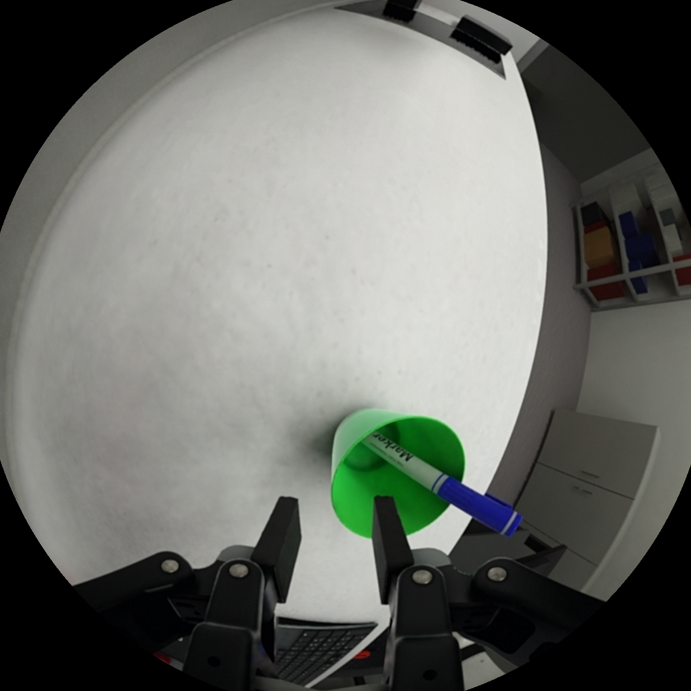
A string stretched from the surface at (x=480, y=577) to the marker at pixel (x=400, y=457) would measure 0.107 m.
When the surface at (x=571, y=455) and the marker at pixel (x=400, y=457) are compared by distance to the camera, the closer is the marker at pixel (x=400, y=457).
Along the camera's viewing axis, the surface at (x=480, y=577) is 0.035 m out.
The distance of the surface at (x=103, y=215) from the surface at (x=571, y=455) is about 2.037 m.
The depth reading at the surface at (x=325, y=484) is 0.184 m.
